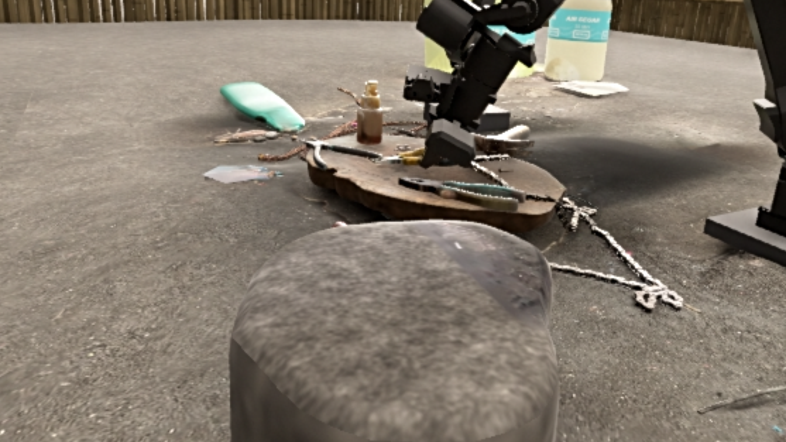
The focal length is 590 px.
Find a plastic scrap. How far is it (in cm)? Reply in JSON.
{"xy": [250, 174], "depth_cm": 89.4}
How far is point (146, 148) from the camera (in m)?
1.08
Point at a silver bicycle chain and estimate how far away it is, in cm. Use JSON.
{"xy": [580, 212], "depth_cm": 82.2}
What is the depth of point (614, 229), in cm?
78.2
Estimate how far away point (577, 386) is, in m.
0.46
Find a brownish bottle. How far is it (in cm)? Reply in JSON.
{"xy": [364, 117], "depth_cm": 91.8}
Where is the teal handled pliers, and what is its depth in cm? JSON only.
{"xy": [488, 201], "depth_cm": 69.5}
